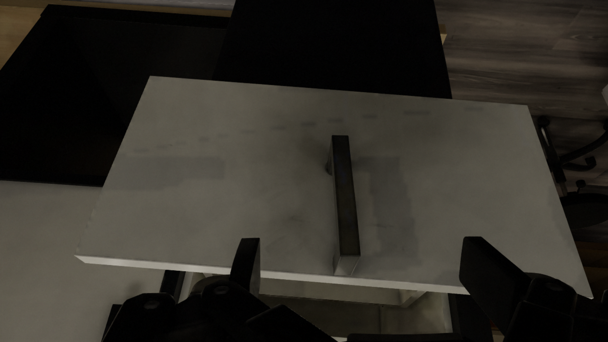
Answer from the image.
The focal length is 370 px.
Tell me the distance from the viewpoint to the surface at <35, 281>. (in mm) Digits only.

436

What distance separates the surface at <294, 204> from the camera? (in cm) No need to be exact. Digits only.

26

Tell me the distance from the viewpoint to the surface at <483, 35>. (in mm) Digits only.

1685

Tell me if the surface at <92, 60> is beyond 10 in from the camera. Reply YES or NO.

YES

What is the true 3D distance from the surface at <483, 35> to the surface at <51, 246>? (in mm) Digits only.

1825

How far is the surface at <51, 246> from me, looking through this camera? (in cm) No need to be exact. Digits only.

46

